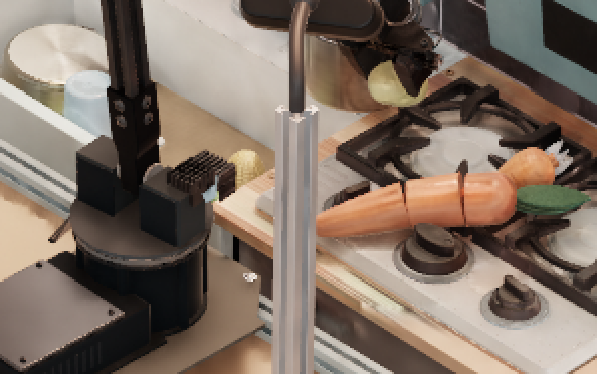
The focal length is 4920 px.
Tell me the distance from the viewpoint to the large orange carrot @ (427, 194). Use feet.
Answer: Maybe 11.5 ft.
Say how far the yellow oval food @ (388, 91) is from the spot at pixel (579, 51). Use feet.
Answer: Approximately 0.5 ft.
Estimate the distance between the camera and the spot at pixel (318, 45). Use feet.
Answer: It's roughly 12.0 ft from the lens.
